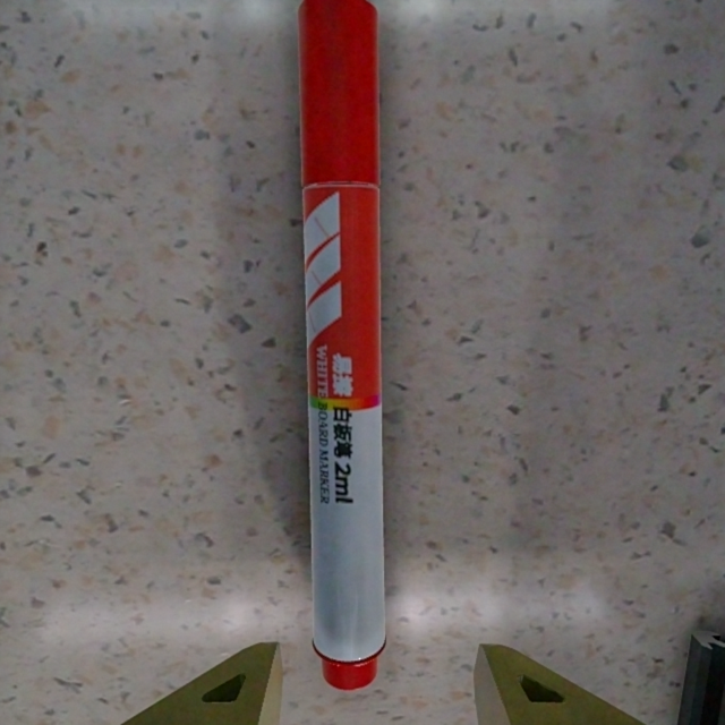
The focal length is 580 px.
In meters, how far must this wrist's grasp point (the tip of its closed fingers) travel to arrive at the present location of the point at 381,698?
0.049

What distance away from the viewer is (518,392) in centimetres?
13.2

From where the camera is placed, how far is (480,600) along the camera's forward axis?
14.0cm

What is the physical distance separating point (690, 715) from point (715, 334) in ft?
0.302

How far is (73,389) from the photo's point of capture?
0.424ft

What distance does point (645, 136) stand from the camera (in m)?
0.123

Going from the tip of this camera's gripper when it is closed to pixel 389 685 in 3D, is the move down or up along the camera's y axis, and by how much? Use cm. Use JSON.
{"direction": "down", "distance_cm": 2.6}

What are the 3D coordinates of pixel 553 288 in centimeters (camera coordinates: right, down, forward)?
(4.2, -1.6, 12.8)

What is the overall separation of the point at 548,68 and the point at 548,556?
4.30 inches

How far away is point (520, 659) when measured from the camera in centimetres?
9.4

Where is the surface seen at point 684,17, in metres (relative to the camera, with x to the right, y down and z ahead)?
(0.066, -0.071, 0.119)

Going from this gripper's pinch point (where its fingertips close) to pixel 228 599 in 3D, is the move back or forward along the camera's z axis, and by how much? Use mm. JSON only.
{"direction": "forward", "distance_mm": 33}

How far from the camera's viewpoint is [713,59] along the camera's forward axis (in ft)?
0.395

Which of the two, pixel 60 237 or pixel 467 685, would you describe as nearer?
pixel 60 237

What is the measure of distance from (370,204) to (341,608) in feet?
0.272

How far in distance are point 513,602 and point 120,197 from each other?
129 mm

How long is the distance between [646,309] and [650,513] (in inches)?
1.91

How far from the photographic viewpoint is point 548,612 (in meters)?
0.141

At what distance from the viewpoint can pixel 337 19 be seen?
0.336 ft

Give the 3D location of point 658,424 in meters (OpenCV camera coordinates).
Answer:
(0.068, 0.014, 0.134)

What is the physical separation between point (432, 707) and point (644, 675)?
5.4 cm

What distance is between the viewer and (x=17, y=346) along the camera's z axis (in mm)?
127

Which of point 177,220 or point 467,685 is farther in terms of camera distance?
point 467,685

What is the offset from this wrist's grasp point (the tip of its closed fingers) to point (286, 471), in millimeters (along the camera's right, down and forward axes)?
(-20, -29, 28)
